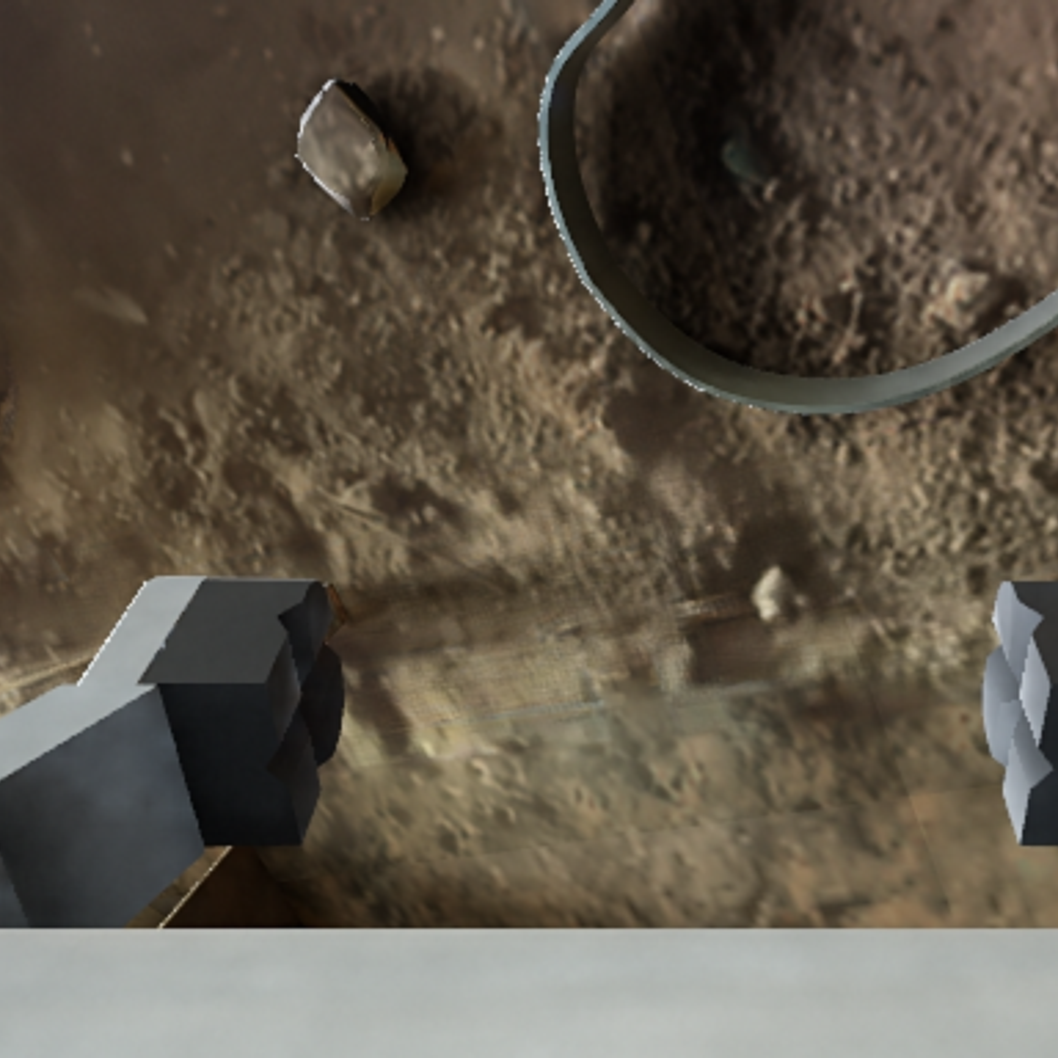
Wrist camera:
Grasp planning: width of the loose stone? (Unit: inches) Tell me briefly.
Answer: About 1.5 inches, judging by the image.
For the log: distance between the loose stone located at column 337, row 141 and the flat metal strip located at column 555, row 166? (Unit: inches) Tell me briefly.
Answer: Just about 3.0 inches.
